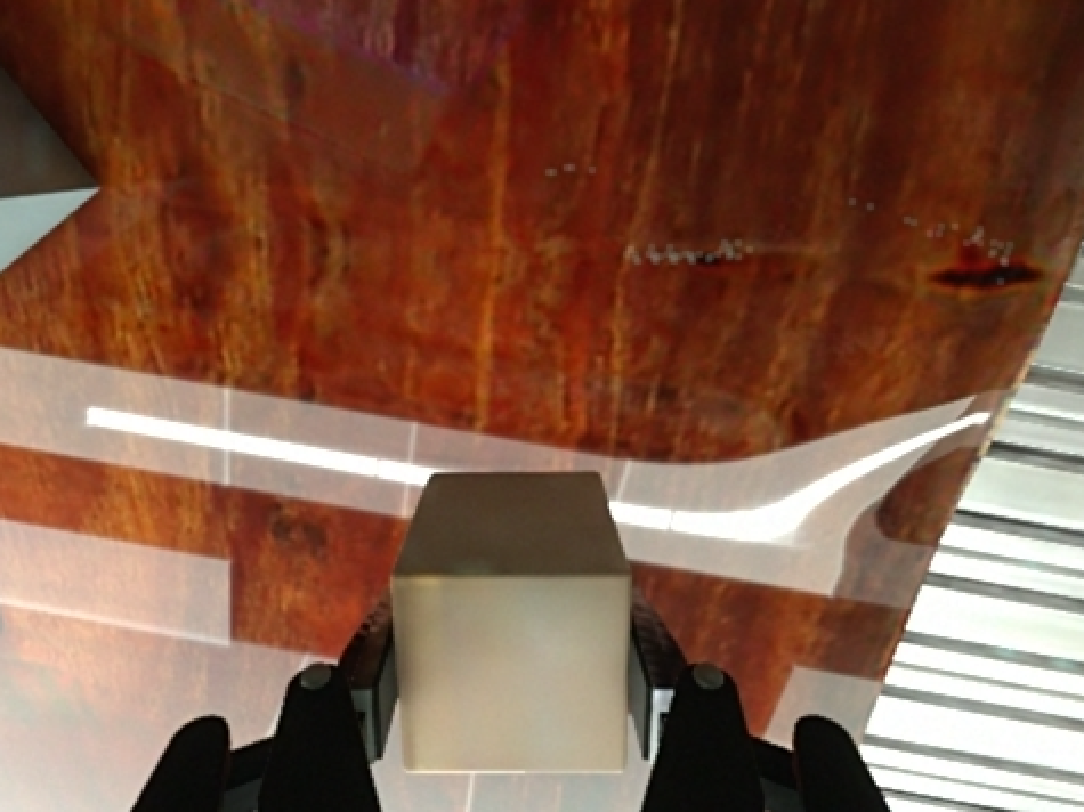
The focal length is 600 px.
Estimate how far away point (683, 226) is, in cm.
26.8
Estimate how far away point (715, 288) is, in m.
0.275
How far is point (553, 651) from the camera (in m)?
0.142
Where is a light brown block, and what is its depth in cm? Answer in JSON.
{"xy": [546, 623], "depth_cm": 14.0}
